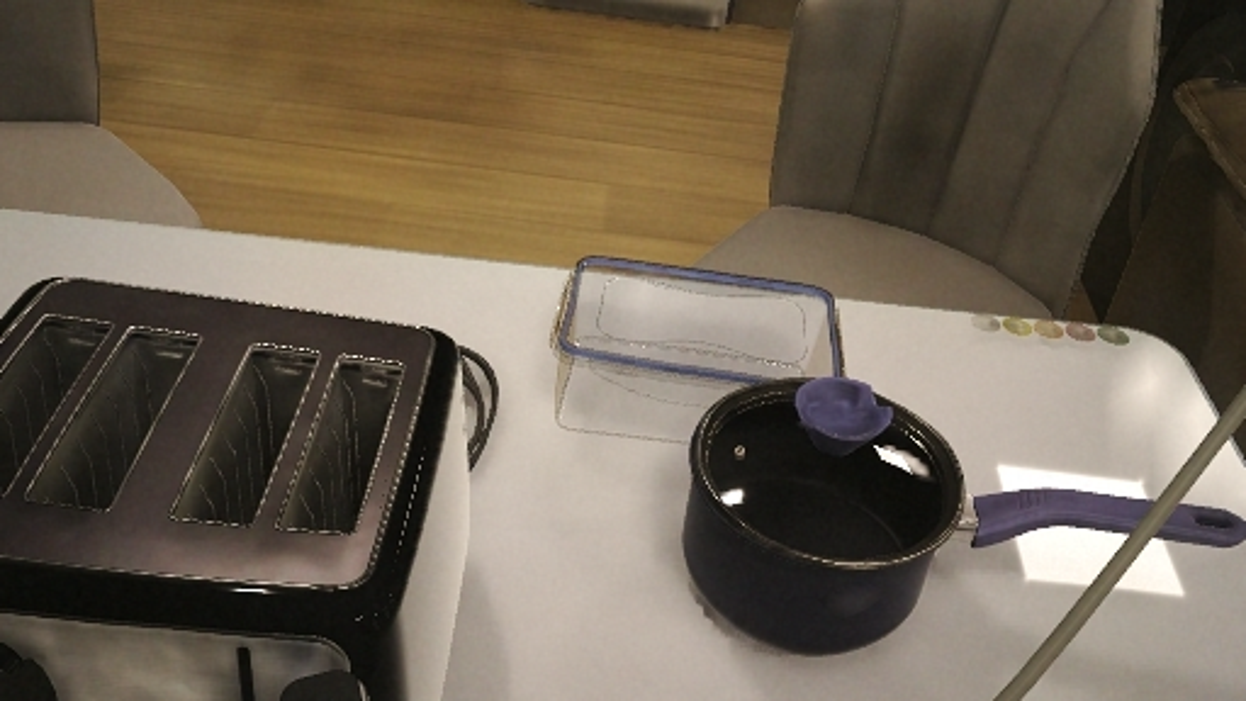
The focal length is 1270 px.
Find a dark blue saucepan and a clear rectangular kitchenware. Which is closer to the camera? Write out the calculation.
Dark blue saucepan: at (762, 580), depth ≈ 73.3 cm
Clear rectangular kitchenware: at (697, 339), depth ≈ 88.4 cm
Depths: 73.3 < 88.4
Closer: dark blue saucepan
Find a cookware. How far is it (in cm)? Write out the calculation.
Pixel: (872, 505)
Edge pixels: (699, 473), (963, 473)
Apparent size = 963 − 699 = 264 px
True size ≈ 16.3 cm
Depth = focal length × true size / apparent size = 1270 × 16.3 / 264 = 78.4 cm
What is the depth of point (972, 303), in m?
1.61
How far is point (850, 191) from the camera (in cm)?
176.0
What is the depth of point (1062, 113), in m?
1.58
